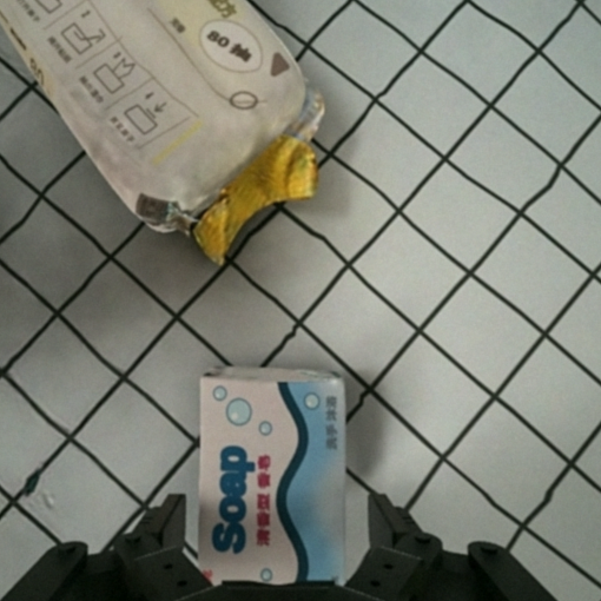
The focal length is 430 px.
Point (390,226) is on the left or the right of the end effector?
A. left B. right
B
If I wanted my jaws lined up with point (90,409), how far would I slide sideways?
A. left 0.090 meters B. right 0.090 meters
A
Up or down, and how much, to bring the fingers in line with point (390,226) in the wrist camera picture?
A. down 0.130 meters B. up 0.130 meters
B
tcp to point (90,409) along the approach axis, how far
A. 0.022 meters B. 0.010 meters
A
Point (390,226): still ahead of the fingertips after they advance 0.01 meters in the direction they face?
A. No B. Yes
B
